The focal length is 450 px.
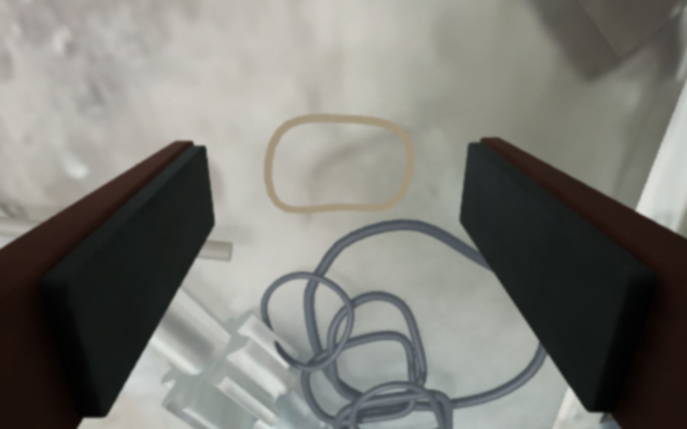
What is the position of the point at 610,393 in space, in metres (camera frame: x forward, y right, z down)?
(0.054, 0.031, 0.021)

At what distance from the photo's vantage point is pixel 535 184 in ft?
0.245

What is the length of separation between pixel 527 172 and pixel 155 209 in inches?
2.45

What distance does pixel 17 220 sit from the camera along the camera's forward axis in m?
0.125

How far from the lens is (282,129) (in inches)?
5.03

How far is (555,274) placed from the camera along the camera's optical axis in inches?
2.49

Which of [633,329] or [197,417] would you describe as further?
[197,417]

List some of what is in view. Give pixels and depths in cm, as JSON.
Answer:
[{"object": "long steel gear shaft", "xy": [204, 388], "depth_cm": 13.6}, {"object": "tan ring", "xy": [403, 135], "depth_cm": 12.9}]

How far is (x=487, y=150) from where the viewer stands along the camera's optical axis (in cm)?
9.5

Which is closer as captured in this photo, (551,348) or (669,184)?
(551,348)

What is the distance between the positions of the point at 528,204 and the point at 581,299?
1.9cm

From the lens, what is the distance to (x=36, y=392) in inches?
1.78

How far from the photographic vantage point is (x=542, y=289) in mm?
67

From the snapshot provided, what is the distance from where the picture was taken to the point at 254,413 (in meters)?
0.137

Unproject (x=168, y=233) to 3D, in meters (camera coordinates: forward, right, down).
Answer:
(0.076, -0.030, 0.003)

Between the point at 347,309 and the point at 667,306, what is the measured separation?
105 mm

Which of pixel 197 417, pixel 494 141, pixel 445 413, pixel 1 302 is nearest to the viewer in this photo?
pixel 1 302

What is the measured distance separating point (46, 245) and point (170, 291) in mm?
27
